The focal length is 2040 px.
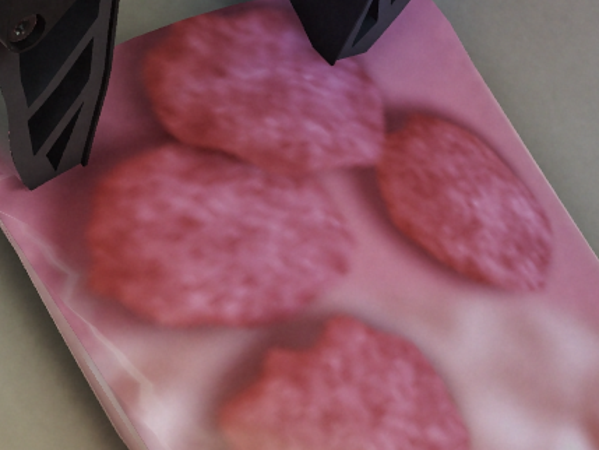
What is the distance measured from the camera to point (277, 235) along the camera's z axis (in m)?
0.329

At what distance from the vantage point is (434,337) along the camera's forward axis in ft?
1.090

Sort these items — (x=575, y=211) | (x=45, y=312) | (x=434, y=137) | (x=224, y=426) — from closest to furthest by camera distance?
1. (x=224, y=426)
2. (x=45, y=312)
3. (x=434, y=137)
4. (x=575, y=211)

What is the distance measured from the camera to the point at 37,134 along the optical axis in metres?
0.313

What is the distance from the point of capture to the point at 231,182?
332 millimetres

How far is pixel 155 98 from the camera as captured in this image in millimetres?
337

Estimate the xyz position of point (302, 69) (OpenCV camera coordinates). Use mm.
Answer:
(0, -27, 353)

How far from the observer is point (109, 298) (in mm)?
317

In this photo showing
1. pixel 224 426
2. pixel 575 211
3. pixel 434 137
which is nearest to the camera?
pixel 224 426

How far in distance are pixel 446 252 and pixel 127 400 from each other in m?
0.063

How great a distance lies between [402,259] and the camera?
1.106 feet

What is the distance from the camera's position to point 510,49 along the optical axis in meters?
0.409

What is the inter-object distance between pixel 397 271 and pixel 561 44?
0.327 ft

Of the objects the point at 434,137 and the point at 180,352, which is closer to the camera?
the point at 180,352

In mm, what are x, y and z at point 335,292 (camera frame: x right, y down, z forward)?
(6, 11, 328)

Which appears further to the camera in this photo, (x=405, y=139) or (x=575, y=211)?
(x=575, y=211)

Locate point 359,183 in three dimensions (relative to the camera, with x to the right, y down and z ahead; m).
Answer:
(0.010, -0.007, 0.342)

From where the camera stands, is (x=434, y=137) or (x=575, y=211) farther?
(x=575, y=211)

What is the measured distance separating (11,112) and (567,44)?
0.508 feet

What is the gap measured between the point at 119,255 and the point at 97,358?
0.68 inches

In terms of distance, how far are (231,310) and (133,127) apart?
0.036 metres

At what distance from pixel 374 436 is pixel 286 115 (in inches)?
2.32

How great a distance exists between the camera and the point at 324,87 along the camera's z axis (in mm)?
352
